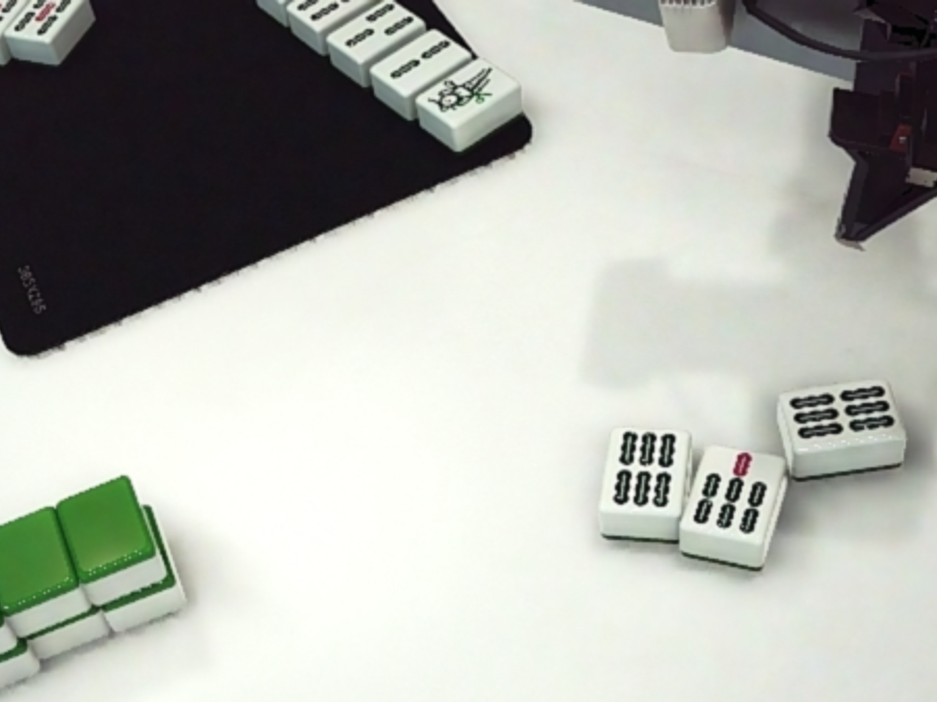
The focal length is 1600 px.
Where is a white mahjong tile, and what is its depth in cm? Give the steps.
Pixel: (441, 115)
Endpoints: (426, 134), (512, 79)
Size in the image = sqrt((512 - 426)^2 + (134 - 79)^2) = 102 px
Actual size ≈ 5.1 cm
Distance = focal length * actual size / size in the image = 1600 * 5.1 / 102 = 80.0 cm
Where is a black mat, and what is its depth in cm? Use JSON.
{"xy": [219, 181], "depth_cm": 83.0}
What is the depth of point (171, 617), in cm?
67.6
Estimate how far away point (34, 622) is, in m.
0.65
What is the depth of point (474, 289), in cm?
75.7
